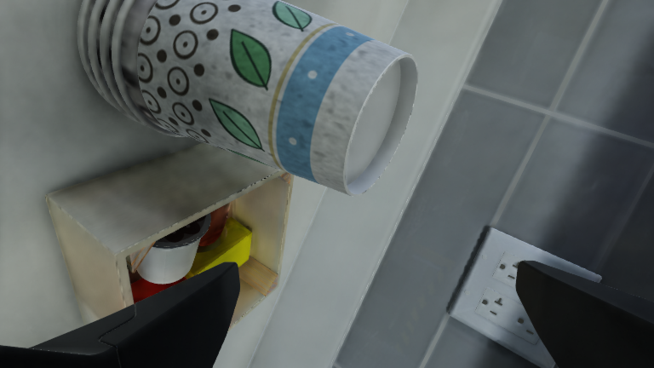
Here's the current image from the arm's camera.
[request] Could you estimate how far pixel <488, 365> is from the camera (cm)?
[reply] 40 centimeters
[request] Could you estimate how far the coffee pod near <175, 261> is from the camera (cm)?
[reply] 21 centimeters
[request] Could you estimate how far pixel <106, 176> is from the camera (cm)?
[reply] 20 centimeters
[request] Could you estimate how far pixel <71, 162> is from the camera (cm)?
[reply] 18 centimeters
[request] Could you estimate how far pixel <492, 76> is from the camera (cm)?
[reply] 41 centimeters
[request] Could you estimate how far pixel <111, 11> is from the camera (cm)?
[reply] 15 centimeters
